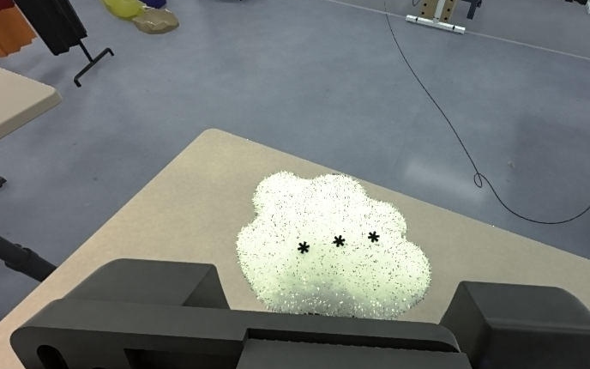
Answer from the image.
Query: Could you check if the surface at (22, 244) is closer to the camera than 2 m?
Result: yep
Query: Could you check if the surface at (393, 114) is closer to the camera than 0.92 m?
Result: nope
Query: Could you check if the surface at (124, 171) is closer to the camera than 1.3 m?
Result: nope
Query: Could you check if the surface at (95, 213) is closer to the camera than 2 m?
Result: yep
Query: Could you check if the surface at (370, 142) is closer to the camera than 1 m?
Result: nope
Query: Could you check if the surface at (306, 112) is closer to the camera than 5 m?
Result: yep
